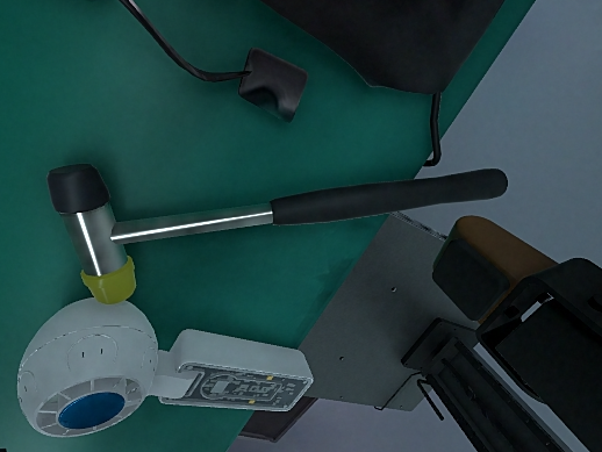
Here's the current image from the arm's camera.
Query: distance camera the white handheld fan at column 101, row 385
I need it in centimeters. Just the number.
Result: 13.3
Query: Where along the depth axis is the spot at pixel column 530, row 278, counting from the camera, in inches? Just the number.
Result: 3.3
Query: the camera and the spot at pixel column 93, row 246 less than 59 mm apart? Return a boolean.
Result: false
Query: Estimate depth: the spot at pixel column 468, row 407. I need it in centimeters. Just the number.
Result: 72.3
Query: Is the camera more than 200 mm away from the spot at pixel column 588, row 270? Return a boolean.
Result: false
